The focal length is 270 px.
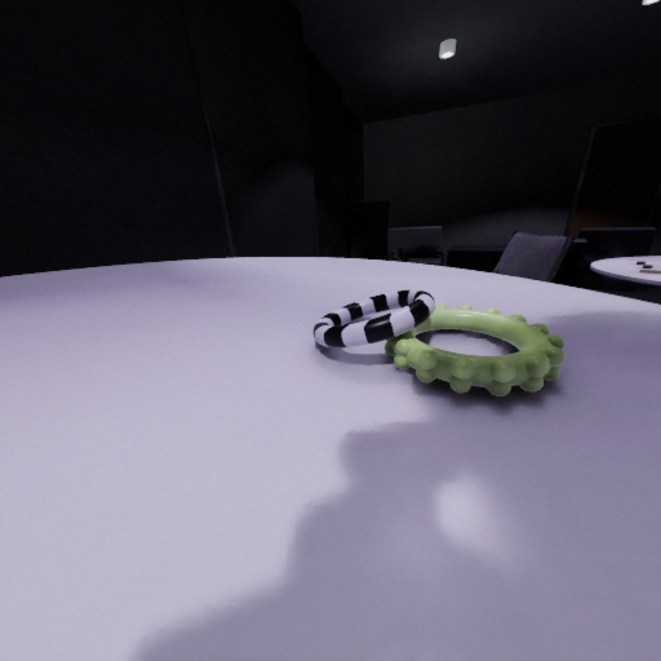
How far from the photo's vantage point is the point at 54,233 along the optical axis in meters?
0.89

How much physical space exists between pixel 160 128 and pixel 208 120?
0.32m

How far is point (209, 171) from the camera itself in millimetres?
1458

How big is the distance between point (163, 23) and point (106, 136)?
2.041 feet

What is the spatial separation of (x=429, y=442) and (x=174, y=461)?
70 mm

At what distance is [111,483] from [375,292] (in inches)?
7.64

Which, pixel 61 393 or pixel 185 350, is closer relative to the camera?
pixel 61 393

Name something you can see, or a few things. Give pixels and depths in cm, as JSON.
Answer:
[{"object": "yellow-green ring", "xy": [464, 371], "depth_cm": 9.0}]

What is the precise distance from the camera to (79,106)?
0.92 m

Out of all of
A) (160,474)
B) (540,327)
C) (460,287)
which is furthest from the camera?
(460,287)

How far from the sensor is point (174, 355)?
0.14 m

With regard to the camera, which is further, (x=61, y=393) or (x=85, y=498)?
(x=61, y=393)

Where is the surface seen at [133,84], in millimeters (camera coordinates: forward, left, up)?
(1074, 769, 961)

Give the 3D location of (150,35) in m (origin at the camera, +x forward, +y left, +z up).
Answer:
(1.118, 0.733, 1.200)

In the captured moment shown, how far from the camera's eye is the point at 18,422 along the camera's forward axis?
0.310 ft

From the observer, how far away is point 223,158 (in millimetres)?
1534

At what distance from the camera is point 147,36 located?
3.640 feet

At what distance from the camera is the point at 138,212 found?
1.13 meters
